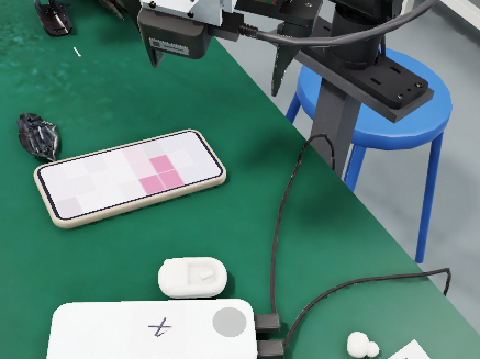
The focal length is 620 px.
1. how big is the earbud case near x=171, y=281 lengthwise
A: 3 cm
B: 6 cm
B
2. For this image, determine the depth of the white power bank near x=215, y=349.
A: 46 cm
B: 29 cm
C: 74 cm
A
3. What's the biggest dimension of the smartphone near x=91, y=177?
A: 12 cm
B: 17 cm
B
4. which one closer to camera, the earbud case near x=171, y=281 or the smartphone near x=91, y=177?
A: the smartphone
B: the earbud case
B
